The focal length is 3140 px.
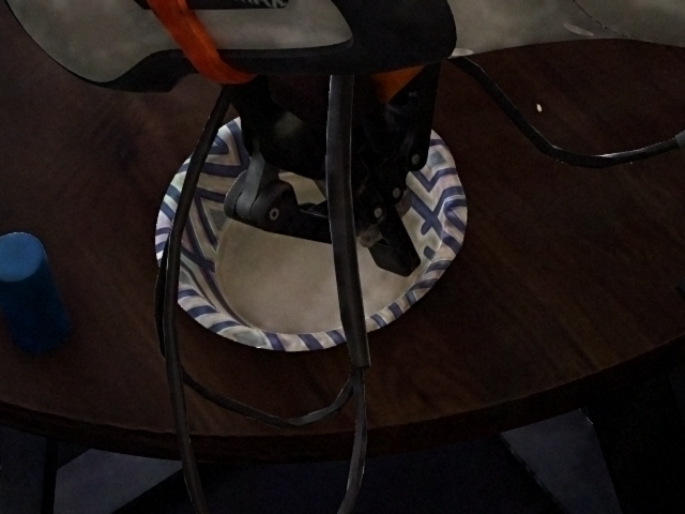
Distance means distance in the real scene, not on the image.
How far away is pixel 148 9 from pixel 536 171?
441mm

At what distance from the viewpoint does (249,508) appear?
194.0cm

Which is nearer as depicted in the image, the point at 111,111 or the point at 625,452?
the point at 111,111

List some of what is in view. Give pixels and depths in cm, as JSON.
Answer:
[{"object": "blue cylinder", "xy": [30, 301], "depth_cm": 147.2}]

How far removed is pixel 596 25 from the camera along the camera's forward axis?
100.0 cm

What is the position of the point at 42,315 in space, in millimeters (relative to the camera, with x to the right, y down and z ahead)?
(-142, 28, 1483)

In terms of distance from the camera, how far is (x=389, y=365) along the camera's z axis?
58.06 inches

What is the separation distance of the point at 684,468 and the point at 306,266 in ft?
1.213

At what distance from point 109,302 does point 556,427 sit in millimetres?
488

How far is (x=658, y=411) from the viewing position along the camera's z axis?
1.763m

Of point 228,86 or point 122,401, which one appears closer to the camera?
point 228,86

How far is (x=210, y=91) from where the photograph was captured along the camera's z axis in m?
1.588

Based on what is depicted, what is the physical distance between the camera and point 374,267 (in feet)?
4.948

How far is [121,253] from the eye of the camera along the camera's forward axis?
60.45 inches

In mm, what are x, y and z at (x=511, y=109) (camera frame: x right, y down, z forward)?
(60, -53, 1126)

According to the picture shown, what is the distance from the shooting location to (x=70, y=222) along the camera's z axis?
1.551 metres

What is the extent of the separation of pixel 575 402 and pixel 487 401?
4.4 cm

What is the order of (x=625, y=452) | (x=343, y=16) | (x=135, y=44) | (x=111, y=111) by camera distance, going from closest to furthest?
(x=343, y=16), (x=135, y=44), (x=111, y=111), (x=625, y=452)
